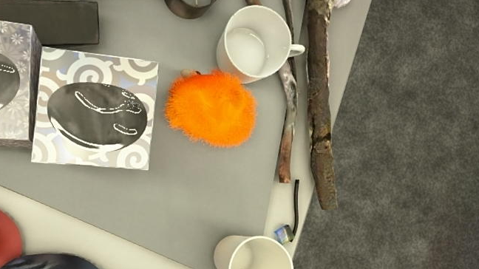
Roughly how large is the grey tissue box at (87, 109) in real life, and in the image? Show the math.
Real size: about 10.9 cm
Opposite edges: (37, 104), (153, 116)
Apparent size = sqrt((153 - 37)^2 + (116 - 104)^2) = 117 px
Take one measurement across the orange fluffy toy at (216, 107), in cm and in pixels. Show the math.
Real size: about 11.5 cm
Opposite edges: (167, 96), (253, 116)
Apparent size = sqrt((253 - 167)^2 + (116 - 96)^2) = 88 px
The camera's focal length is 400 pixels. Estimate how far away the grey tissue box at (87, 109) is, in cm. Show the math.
Depth = focal length * real size / apparent size = 400 * 10.9 / 117 = 37.3 cm
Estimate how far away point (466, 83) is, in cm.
156.4
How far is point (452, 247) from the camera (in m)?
1.51
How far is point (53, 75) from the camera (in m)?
0.38
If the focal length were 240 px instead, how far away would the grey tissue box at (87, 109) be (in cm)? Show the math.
Depth = focal length * real size / apparent size = 240 * 10.9 / 117 = 22.4 cm
